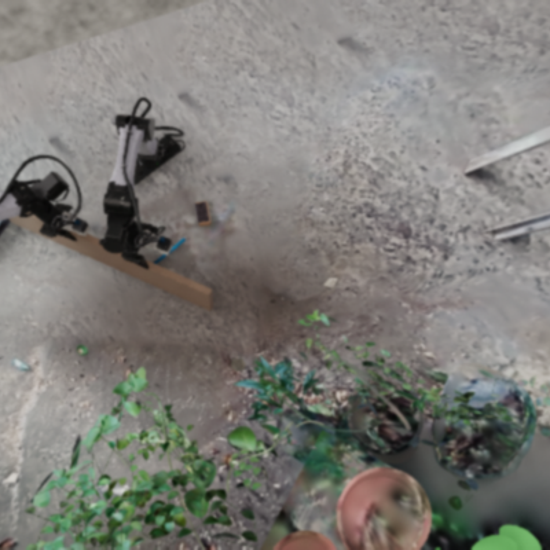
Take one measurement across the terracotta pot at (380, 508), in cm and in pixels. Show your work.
Real span ≈ 23.8 cm
Opposite edges: (336, 508), (431, 508)
Span in pixels = 431 - 336 = 95 px
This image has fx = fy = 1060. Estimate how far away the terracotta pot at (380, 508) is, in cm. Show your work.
Distance from the camera = focal length · real span / span in pixels = 1060 · 23.8 / 95 = 265.6 cm
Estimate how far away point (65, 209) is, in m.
3.015
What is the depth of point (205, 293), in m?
3.053
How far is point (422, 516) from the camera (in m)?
2.662
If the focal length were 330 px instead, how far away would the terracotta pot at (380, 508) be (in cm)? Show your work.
Distance from the camera = focal length · real span / span in pixels = 330 · 23.8 / 95 = 82.7 cm
